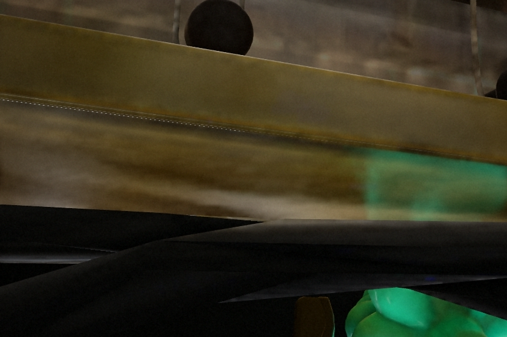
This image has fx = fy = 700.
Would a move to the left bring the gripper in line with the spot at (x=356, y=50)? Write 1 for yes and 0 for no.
1
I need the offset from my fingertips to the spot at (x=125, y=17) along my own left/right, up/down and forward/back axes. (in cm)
left: 9 cm, up: 7 cm, forward: 7 cm
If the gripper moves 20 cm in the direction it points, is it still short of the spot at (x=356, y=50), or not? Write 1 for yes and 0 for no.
0
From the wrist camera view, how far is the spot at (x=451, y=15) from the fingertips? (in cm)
14 cm
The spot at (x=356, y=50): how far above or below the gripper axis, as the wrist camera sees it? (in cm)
up: 6 cm
